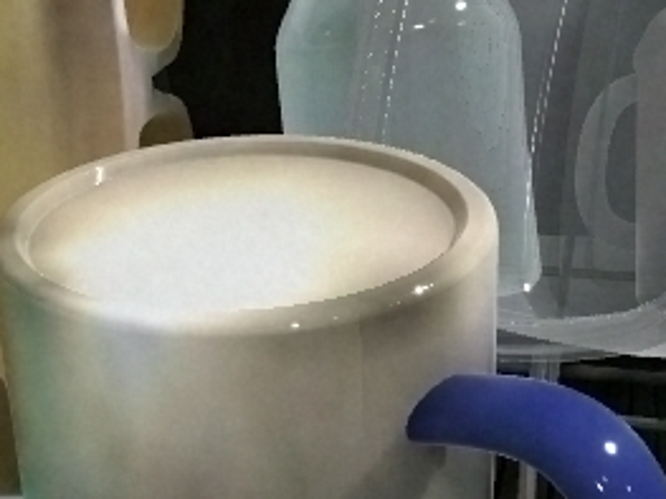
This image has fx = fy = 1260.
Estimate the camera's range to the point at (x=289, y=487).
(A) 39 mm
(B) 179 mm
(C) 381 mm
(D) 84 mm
B
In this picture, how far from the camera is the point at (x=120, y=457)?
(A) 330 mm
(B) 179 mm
B
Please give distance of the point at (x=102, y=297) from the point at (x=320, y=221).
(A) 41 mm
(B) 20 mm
A
